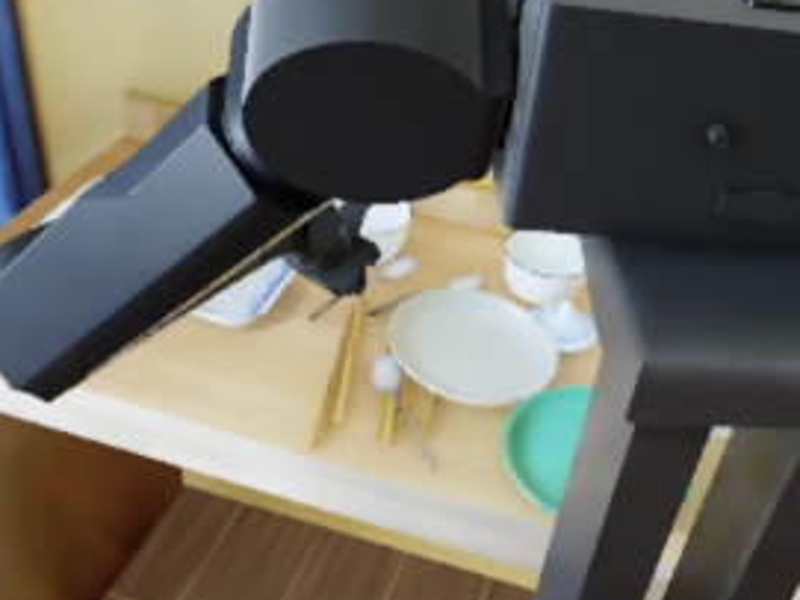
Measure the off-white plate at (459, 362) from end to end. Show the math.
Real size ≈ 19.1 cm
Edge pixels: (390, 345), (554, 345)
Apparent size = 554 - 390 = 164 px
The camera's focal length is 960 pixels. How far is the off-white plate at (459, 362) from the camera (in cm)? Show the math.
Depth = focal length * real size / apparent size = 960 * 19.1 / 164 = 111.8 cm
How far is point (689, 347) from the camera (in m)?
0.437
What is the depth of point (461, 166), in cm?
49.3
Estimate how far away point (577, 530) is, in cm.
56.4
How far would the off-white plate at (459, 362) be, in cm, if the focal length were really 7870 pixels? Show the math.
Depth = focal length * real size / apparent size = 7870 * 19.1 / 164 = 916.6 cm
